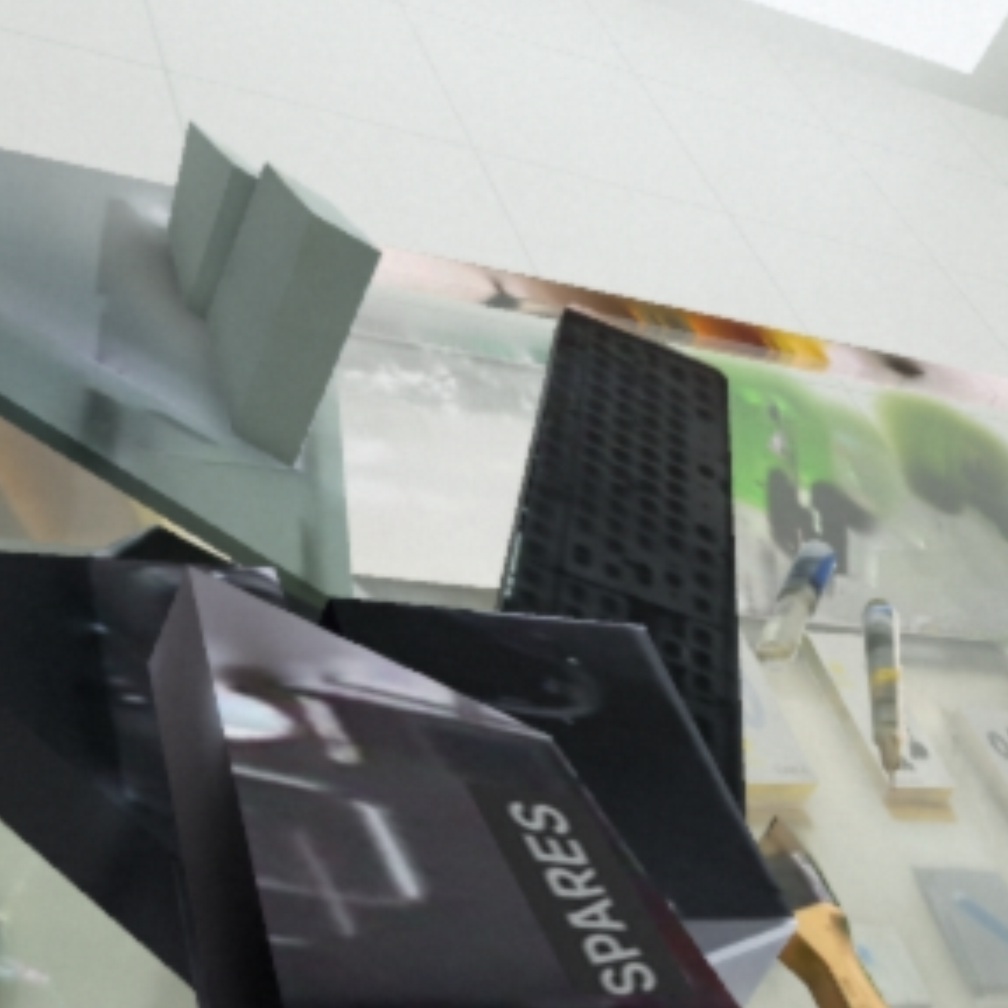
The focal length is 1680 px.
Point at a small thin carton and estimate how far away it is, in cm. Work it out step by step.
Position in the image: (218, 183)
Opposite edges: (191, 311), (224, 143)
Apparent size = sqrt((224 - 191)^2 + (311 - 143)^2) = 171 px
Real size: about 9.1 cm
Distance from the camera = focal length * real size / apparent size = 1680 * 9.1 / 171 = 89.4 cm
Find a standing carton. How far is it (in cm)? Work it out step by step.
Position in the image: (309, 257)
Opposite edges: (231, 432), (327, 199)
Apparent size = sqrt((327 - 231)^2 + (432 - 199)^2) = 252 px
Real size: about 12.8 cm
Distance from the camera = focal length * real size / apparent size = 1680 * 12.8 / 252 = 85.3 cm
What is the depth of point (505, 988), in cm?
40.0
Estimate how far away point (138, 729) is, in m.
0.505
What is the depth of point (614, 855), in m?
0.450
